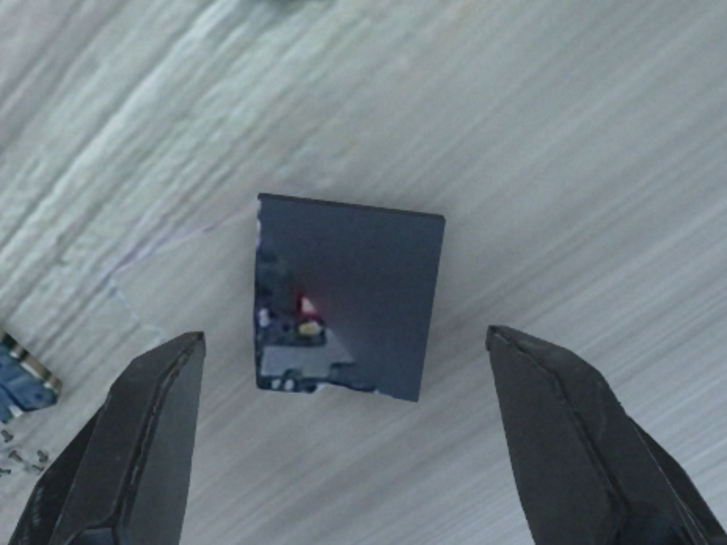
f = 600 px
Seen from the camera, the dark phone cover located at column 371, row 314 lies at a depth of 14.8 centimetres.
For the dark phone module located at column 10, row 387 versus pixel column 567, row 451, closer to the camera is pixel column 567, row 451.
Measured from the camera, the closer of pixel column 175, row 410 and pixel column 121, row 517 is pixel column 121, row 517.
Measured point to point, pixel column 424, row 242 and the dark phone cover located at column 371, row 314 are 2.3 centimetres apart.
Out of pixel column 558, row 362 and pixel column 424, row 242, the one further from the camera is pixel column 424, row 242.
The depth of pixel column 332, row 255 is 13.9 centimetres.
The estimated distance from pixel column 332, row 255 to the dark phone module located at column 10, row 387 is 9.2 centimetres.
